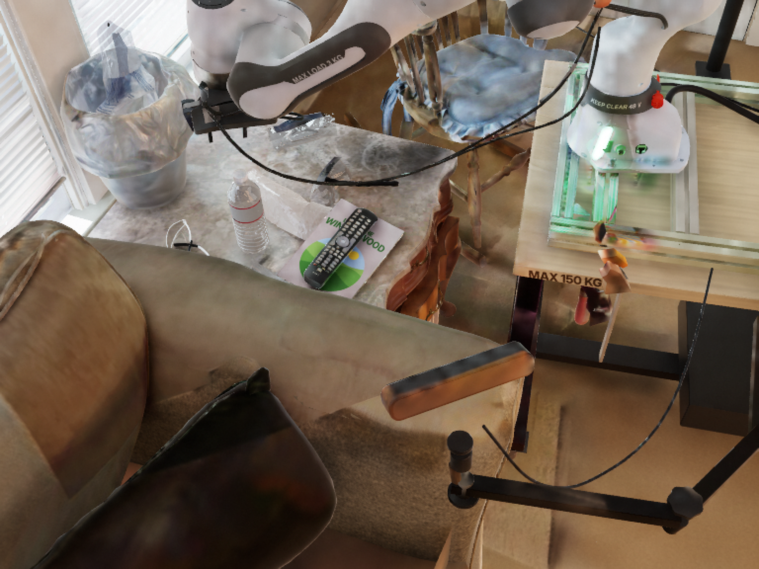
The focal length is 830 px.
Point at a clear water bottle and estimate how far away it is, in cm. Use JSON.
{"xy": [245, 218], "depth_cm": 159.4}
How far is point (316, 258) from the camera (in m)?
1.61
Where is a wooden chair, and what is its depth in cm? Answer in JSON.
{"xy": [426, 30], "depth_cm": 192.2}
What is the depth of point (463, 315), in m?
2.26
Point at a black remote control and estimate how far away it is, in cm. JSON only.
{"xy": [356, 226], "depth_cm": 165.7}
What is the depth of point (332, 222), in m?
1.69
